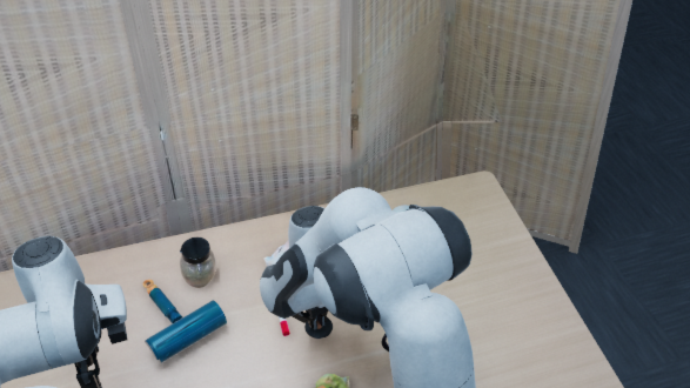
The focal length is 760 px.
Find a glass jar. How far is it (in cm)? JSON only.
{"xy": [196, 275], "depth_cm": 177.3}
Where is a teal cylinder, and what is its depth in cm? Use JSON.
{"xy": [189, 330], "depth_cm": 166.1}
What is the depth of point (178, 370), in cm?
165.8
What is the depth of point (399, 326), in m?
0.968
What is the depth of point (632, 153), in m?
3.048
